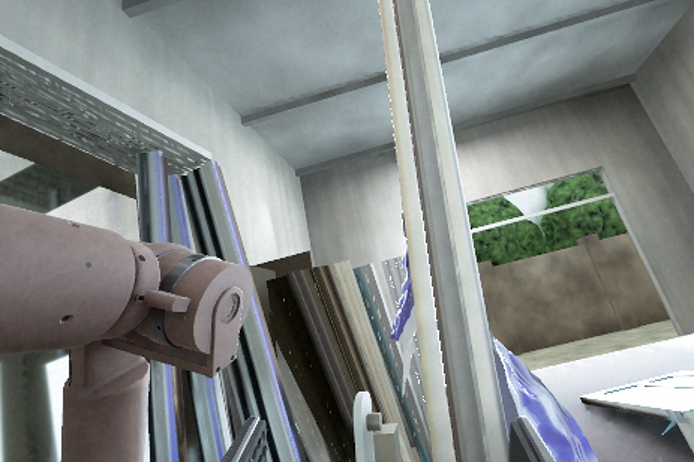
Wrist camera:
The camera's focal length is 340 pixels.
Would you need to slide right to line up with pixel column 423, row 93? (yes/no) yes
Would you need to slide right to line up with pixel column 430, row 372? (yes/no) yes
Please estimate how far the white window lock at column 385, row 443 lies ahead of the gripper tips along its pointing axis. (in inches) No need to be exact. ~2 in
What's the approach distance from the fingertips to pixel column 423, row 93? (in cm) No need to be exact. ~11 cm
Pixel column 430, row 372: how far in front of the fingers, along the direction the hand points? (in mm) ~29 mm
